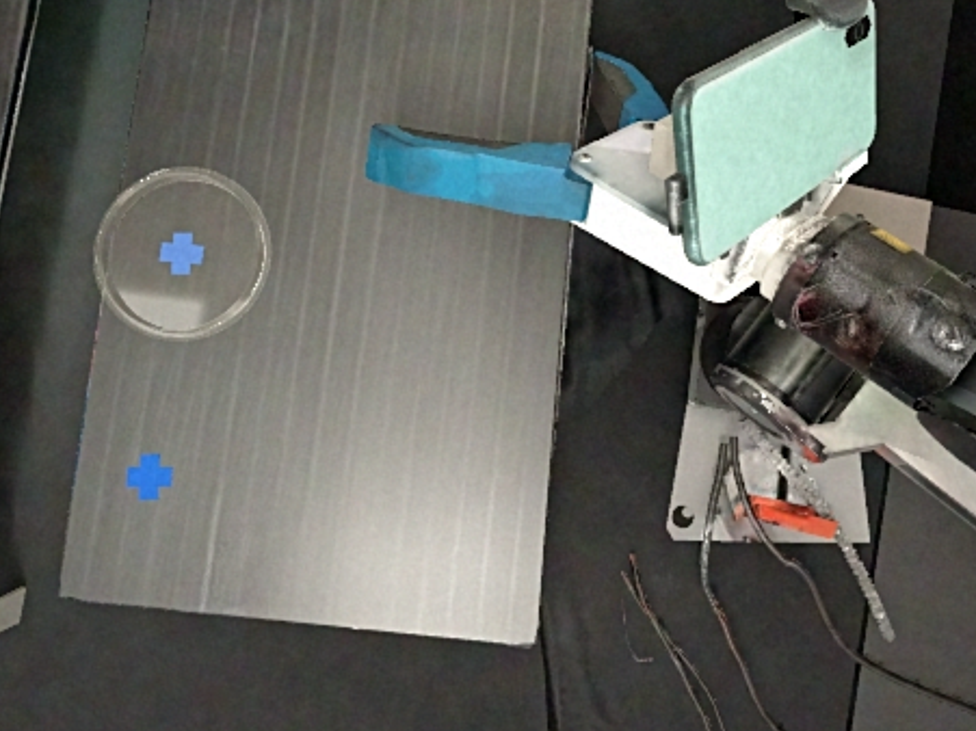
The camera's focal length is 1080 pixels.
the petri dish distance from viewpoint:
58.8 cm
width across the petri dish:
9.1 cm
